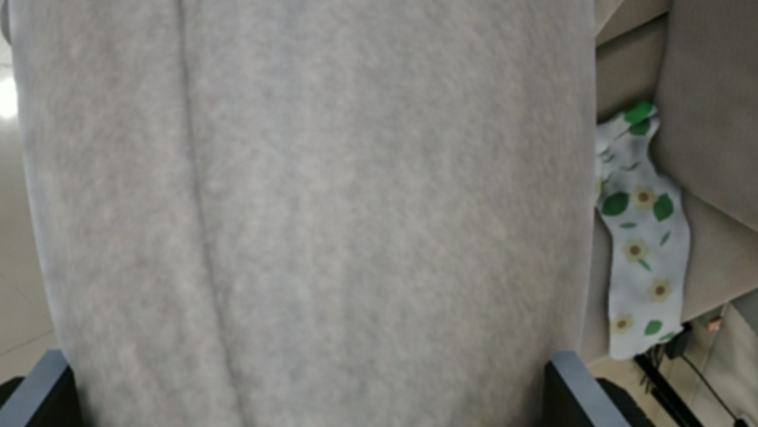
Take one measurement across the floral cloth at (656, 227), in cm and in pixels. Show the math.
Actual size ≈ 10.0 cm
Endpoints: (610, 232), (688, 224)
Size in the image = sqrt((688 - 610)^2 + (232 - 224)^2) = 78 px
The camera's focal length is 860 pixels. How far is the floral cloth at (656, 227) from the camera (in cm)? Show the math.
Depth = focal length * actual size / size in the image = 860 * 10.0 / 78 = 110.3 cm
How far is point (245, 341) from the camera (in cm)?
10.6
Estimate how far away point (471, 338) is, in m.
0.119
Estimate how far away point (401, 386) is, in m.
0.108
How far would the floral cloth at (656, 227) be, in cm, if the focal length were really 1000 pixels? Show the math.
Depth = focal length * actual size / size in the image = 1000 * 10.0 / 78 = 128.2 cm
